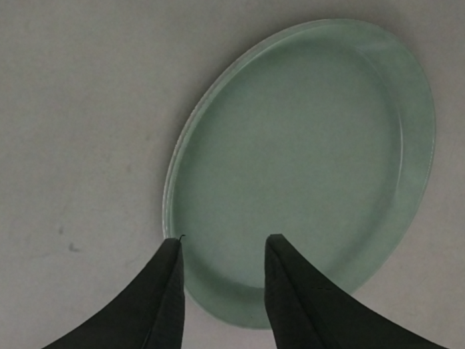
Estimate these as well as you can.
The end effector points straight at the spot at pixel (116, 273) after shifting 5.6 cm to the left and 5.7 cm down.
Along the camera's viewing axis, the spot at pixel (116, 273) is 20.2 cm out.
